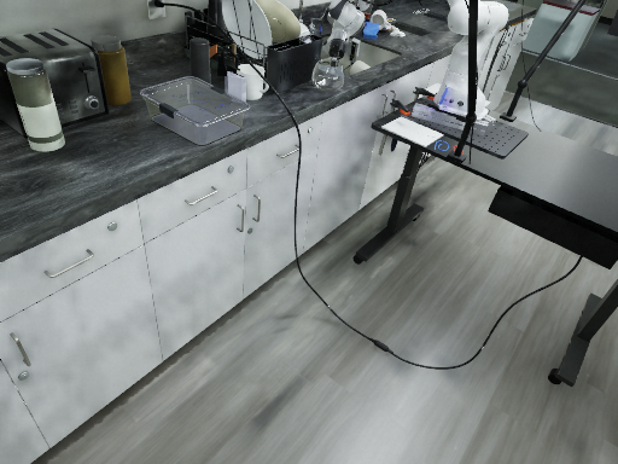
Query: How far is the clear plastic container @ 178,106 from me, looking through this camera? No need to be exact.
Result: 1.2 m.
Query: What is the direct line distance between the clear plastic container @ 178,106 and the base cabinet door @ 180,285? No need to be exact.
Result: 0.6 m.
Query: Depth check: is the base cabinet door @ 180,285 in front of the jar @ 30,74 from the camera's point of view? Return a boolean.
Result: False
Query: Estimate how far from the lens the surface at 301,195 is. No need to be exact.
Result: 1.8 m.
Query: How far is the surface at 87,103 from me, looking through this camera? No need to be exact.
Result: 1.2 m.
